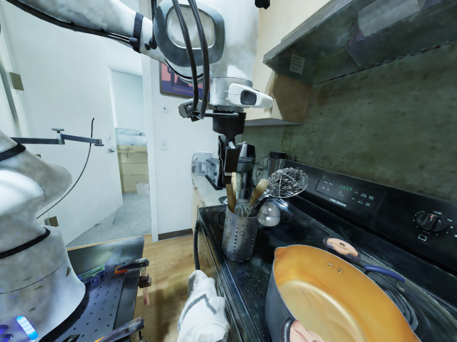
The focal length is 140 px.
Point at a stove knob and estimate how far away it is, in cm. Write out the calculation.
Location: (435, 221)
Edges: (431, 213), (431, 231)
Size in the image = 231 - 213 = 18 px
Physical size ≈ 5.3 cm
Depth = focal length * physical size / size in the image = 140 * 5.3 / 18 = 41.2 cm
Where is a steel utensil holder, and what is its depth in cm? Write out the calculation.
Location: (243, 257)
Edges: (223, 230), (255, 236)
Size in the image = sqrt((255 - 223)^2 + (236 - 230)^2) = 33 px
Physical size ≈ 11.3 cm
Depth = focal length * physical size / size in the image = 140 * 11.3 / 33 = 47.9 cm
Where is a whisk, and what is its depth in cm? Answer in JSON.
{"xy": [242, 205], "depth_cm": 40.8}
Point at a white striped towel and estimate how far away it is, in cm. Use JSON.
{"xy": [207, 307], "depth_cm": 37.9}
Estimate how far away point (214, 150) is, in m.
1.665
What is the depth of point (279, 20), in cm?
72.2
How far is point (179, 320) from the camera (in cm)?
39.1
